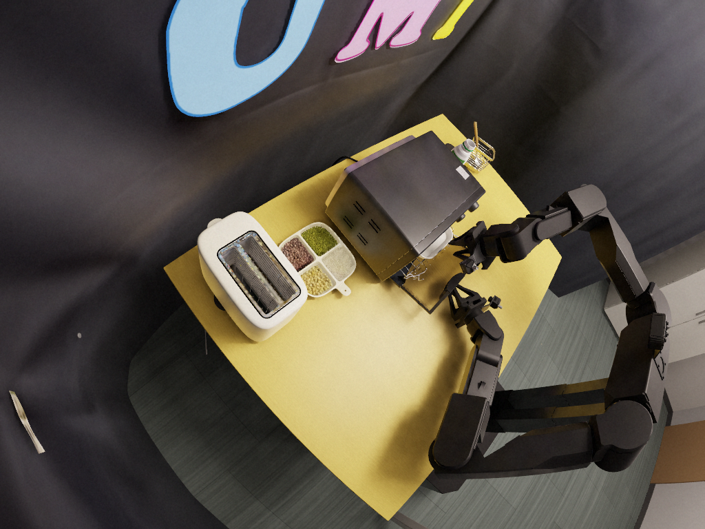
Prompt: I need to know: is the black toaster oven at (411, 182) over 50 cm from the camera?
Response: Yes

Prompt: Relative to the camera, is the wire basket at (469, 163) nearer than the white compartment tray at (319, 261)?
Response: No

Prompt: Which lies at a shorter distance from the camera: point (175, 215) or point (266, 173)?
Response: Point (175, 215)

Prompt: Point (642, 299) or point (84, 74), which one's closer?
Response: Point (84, 74)

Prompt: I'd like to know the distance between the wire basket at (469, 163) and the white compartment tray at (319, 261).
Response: Approx. 72.4 cm

